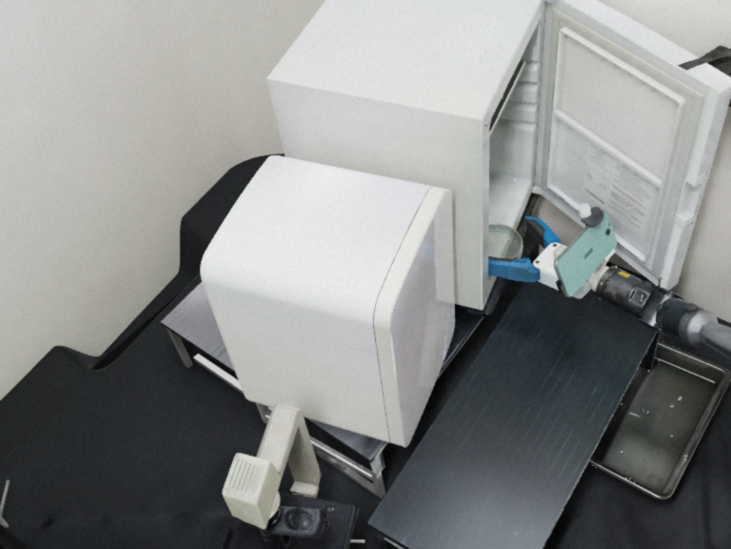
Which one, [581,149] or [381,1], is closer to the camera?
[381,1]

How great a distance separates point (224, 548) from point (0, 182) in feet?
2.523

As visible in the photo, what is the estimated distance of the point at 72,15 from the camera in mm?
1541

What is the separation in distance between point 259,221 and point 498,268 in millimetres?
448

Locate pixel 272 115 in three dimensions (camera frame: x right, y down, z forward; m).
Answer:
(-0.221, -0.377, 2.025)

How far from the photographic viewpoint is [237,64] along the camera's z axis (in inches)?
74.83

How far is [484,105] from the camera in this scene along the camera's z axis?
1.188 m

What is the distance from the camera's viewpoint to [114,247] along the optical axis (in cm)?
184.9

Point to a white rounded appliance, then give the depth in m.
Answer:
(357, 325), 1.141 m

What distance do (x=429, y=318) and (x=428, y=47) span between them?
0.412 metres

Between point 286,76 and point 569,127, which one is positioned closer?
point 286,76

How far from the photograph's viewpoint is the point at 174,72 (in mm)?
1816

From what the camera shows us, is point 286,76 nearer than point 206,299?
Yes

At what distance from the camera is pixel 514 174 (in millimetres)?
1640

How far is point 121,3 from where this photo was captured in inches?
64.03

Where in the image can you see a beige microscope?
(285, 441)

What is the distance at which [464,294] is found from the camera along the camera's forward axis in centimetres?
148.1

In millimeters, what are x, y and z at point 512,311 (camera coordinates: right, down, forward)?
(266, 66, 1543)

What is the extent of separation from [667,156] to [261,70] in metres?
0.981
